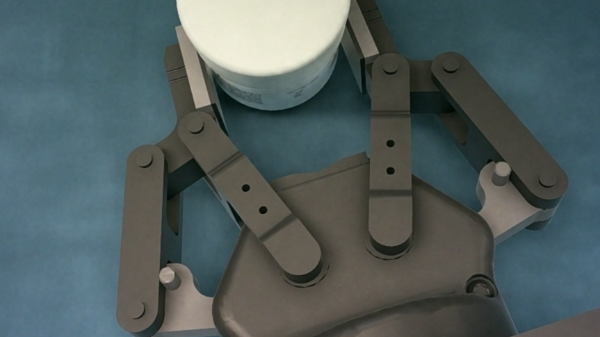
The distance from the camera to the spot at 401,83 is 23.0 centimetres.
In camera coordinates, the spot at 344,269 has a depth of 20.6 centimetres.
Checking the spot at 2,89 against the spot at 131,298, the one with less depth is the spot at 131,298.
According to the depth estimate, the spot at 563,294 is 25.8 centimetres from the camera.
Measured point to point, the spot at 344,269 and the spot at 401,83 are 6.3 centimetres apart.
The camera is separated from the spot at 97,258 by 26.5 centimetres.
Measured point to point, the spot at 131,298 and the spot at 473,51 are 15.7 centimetres apart.
